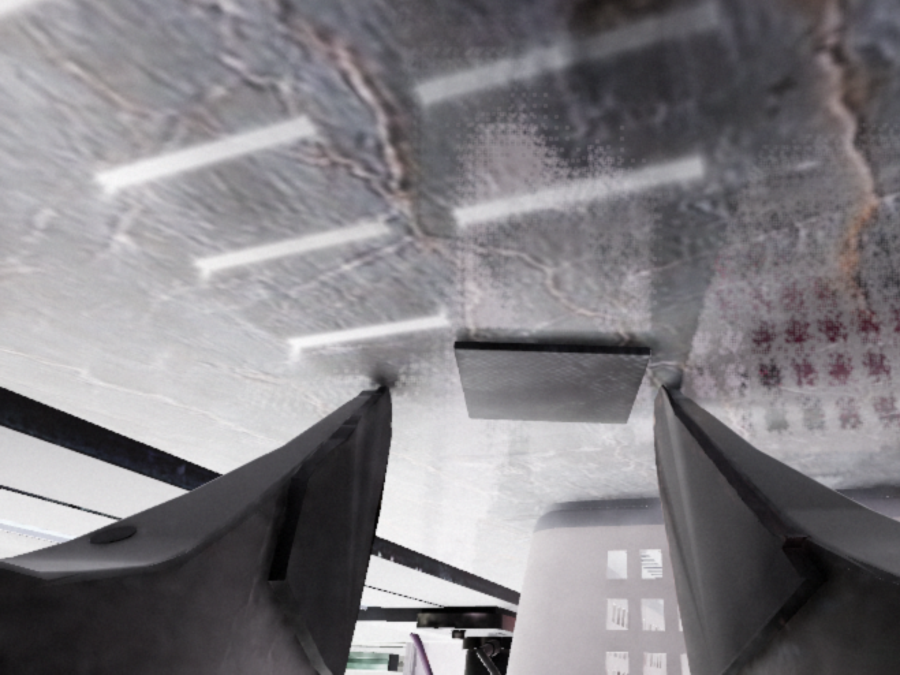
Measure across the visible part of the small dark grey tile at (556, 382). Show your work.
True size ≈ 3.6 cm
Edges: (460, 379), (640, 385)
Apparent size = √((640 − 460)² + (385 − 379)²) = 180 px
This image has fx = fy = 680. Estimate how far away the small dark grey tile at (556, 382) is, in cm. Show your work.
Depth = focal length × true size / apparent size = 680 × 3.6 / 180 = 13.6 cm
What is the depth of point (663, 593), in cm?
19.8
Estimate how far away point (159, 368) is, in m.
0.144
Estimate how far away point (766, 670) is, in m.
0.086
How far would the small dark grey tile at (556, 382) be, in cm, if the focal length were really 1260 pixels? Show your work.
Depth = focal length × true size / apparent size = 1260 × 3.6 / 180 = 25.2 cm
